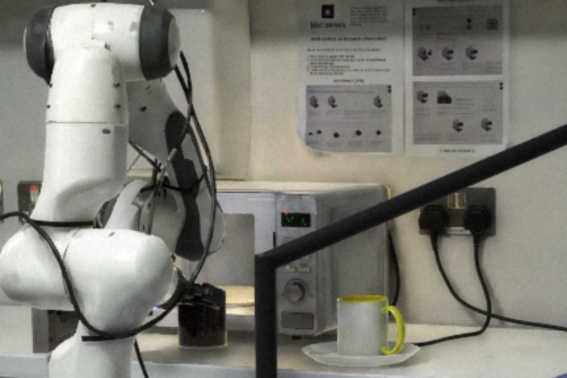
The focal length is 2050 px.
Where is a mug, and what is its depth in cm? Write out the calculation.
Pixel: (360, 332)
Endpoints: (337, 326), (405, 326)
Apparent span = 405 - 337 = 68 px
Physical span ~ 11.0 cm
Depth = focal length * physical span / apparent span = 2050 * 11.0 / 68 = 331.6 cm
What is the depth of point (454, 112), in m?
3.630
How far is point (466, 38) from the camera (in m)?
3.604
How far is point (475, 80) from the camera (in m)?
3.607
